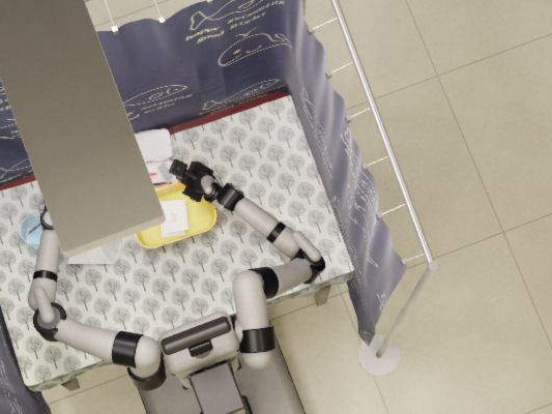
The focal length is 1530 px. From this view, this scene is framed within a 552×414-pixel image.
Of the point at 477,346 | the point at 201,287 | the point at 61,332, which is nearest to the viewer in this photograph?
the point at 61,332

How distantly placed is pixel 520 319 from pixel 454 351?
0.25m

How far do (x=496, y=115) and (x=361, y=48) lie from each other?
52.9cm

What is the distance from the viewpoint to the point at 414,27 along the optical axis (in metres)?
5.41

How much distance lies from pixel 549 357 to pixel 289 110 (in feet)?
4.37

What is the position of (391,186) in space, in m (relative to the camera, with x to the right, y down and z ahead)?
(0.401, -0.070, 5.283)

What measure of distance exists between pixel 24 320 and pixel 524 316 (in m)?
1.75

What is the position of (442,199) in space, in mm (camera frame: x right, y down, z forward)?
(576, -27, 5275)

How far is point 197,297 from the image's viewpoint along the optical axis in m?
4.45

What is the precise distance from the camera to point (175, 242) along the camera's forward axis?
14.701 feet

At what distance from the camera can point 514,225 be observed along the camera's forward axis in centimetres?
525.7

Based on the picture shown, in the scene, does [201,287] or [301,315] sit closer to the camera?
[201,287]

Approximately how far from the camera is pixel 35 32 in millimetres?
2457

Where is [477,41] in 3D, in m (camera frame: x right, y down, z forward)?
(0.714, -0.584, 5.395)

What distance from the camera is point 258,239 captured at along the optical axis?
176.53 inches

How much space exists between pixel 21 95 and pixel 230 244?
2.08 metres

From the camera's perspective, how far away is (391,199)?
17.304 ft

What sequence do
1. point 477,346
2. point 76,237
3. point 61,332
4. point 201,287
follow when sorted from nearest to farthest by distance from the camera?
point 76,237
point 61,332
point 201,287
point 477,346

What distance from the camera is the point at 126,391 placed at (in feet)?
16.83

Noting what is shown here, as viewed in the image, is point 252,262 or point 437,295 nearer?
point 252,262

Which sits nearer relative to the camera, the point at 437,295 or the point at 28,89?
the point at 28,89

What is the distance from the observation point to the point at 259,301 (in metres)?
3.96

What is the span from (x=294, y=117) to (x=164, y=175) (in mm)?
427
